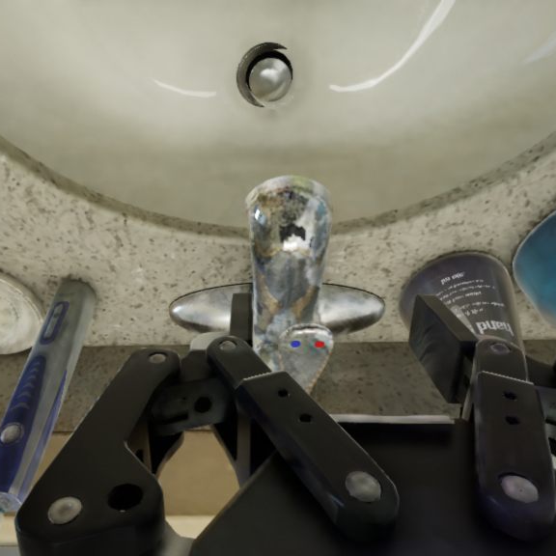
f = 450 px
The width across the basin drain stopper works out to 3.5 cm.
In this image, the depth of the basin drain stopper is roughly 37.2 cm.
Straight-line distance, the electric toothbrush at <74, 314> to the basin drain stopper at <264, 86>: 23.6 cm.
